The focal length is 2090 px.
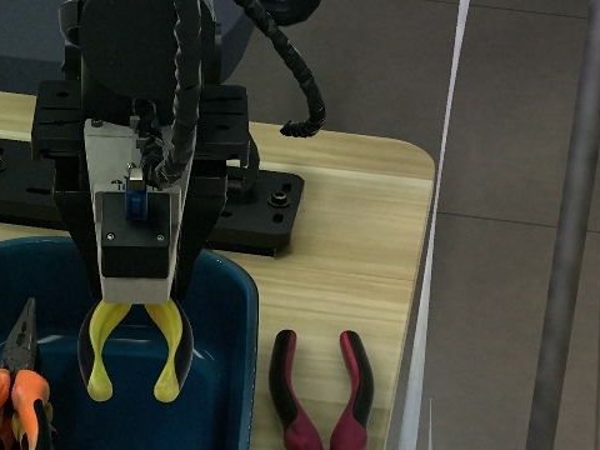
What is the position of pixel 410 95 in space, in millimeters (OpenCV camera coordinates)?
(156, -182, 2940)

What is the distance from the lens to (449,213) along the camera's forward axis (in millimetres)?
2686

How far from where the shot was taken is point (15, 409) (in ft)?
3.506

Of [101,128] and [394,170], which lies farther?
[394,170]

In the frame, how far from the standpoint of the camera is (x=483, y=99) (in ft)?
9.654

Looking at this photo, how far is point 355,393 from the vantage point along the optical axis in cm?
111.0

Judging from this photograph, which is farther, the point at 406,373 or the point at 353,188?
the point at 406,373

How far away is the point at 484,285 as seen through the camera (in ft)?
8.372

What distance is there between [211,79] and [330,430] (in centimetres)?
22.2

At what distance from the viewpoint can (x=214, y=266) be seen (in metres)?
1.127

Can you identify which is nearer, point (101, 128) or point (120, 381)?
point (101, 128)

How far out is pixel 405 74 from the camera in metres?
2.992

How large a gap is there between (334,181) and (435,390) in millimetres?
1083

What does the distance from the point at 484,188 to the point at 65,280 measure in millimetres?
1646

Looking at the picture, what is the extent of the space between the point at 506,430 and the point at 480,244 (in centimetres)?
37.4

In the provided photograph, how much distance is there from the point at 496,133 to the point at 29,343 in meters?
1.840

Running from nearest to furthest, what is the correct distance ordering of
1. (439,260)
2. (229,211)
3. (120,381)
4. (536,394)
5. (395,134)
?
(120,381) < (229,211) < (536,394) < (439,260) < (395,134)

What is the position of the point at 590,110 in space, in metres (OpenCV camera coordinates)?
(0.206, -0.081, 1.479)

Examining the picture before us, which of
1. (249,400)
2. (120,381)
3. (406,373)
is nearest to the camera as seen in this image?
(249,400)

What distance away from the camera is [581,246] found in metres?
1.546

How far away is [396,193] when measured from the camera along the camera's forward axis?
130.8cm

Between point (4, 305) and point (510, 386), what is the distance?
1316 mm

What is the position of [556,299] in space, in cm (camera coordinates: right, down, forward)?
(19.3, 5.6, 157.0)
